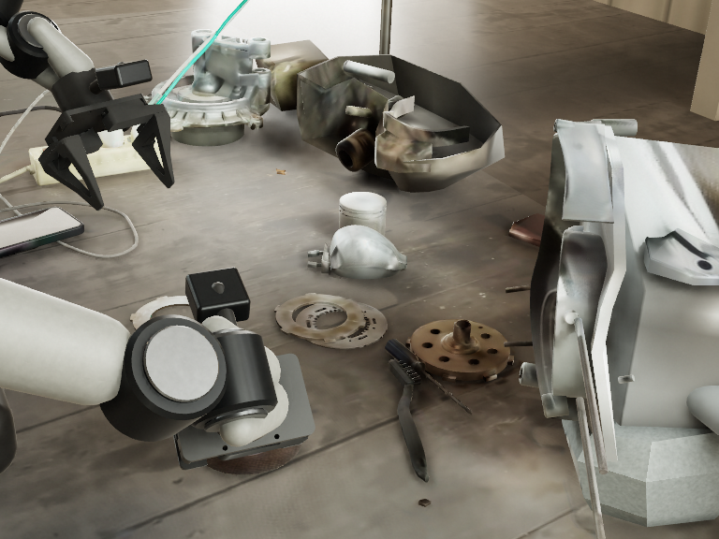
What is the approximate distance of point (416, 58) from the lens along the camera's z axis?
2.02m

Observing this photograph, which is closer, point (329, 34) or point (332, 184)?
point (332, 184)

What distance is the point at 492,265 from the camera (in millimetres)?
1193

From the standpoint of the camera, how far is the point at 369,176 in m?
1.43

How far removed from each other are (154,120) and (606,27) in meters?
1.55

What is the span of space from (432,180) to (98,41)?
1.06 m

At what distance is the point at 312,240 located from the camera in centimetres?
123.7

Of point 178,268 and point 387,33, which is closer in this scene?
point 178,268

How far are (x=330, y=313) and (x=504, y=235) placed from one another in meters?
0.31

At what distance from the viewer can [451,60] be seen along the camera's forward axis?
2.01m

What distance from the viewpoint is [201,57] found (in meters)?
1.50

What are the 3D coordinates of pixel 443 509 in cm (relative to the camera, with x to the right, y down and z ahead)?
(6.9, 19.7, 79.8)

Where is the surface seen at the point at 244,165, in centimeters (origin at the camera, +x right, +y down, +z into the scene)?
(-17.2, -15.6, 145.5)

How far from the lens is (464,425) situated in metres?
0.90

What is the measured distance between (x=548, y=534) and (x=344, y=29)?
1.63 m

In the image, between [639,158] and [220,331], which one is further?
[639,158]

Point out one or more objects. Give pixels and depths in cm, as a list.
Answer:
- friction ring [356, 321]: 105.1 cm
- black phone [11, 237]: 117.2 cm
- bronze clutch hub plate [469, 351]: 99.1 cm

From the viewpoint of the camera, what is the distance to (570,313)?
27.67 inches
